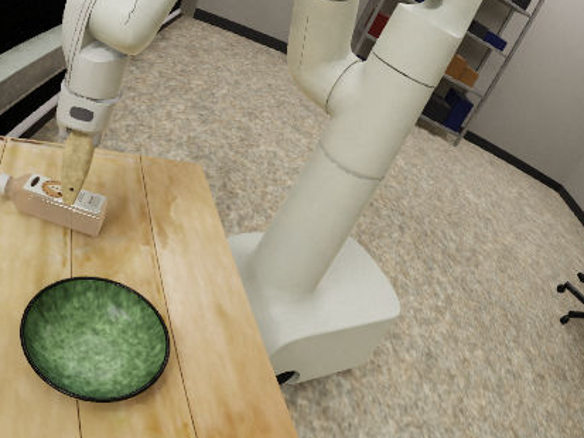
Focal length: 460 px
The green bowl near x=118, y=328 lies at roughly sixty-two centimetres from the camera.
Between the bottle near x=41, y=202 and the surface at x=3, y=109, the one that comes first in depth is the bottle near x=41, y=202.
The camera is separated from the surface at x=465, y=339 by one hundred seventy-seven centimetres.
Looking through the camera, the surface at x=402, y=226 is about two hundred twenty-nine centimetres away.
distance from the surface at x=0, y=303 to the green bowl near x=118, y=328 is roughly eighteen centimetres
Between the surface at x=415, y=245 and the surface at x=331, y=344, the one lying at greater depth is the surface at x=415, y=245.
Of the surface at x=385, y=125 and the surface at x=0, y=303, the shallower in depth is the surface at x=0, y=303.
